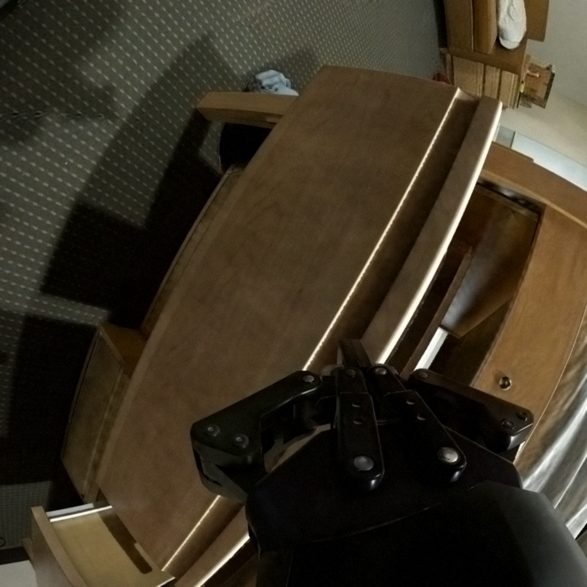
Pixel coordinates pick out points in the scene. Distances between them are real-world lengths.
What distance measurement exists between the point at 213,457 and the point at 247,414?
0.064 ft

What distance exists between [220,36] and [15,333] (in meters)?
0.988

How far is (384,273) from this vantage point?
20.4 centimetres

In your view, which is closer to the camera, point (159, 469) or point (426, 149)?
point (426, 149)

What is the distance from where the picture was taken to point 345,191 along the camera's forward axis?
22.3 cm

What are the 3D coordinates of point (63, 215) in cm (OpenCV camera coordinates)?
(-55.4, -18.8, 54.5)

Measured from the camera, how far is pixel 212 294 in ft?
0.835

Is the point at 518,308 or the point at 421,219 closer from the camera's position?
the point at 421,219

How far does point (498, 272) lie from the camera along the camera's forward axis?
61.3 cm

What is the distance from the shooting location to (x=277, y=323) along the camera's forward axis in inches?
8.76

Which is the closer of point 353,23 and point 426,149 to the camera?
point 426,149

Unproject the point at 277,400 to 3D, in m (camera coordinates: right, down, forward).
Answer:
(-0.006, 0.039, 0.101)

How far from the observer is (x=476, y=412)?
0.093 m

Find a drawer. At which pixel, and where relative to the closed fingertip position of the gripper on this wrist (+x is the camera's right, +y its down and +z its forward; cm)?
(79, 464), offset (-76.5, 55.1, 54.0)

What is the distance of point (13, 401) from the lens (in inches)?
22.40

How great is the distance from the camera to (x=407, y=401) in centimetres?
9.2

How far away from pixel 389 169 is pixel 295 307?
0.131 m

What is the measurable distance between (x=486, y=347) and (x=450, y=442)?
0.734 meters
